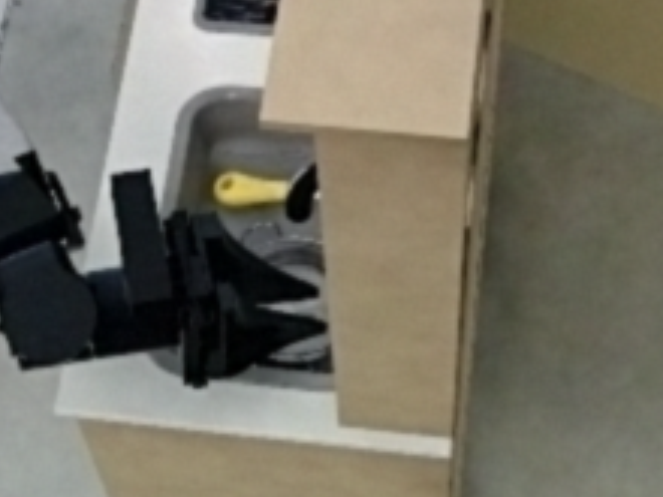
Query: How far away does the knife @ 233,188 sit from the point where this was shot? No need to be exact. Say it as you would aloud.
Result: One hundred forty-eight centimetres
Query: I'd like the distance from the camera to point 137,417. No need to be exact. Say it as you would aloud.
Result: One hundred thirty-five centimetres
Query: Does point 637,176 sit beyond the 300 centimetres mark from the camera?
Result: No
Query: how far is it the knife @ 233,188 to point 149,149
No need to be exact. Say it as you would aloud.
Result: Eight centimetres
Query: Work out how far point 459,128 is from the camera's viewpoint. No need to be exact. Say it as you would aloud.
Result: Ninety-four centimetres
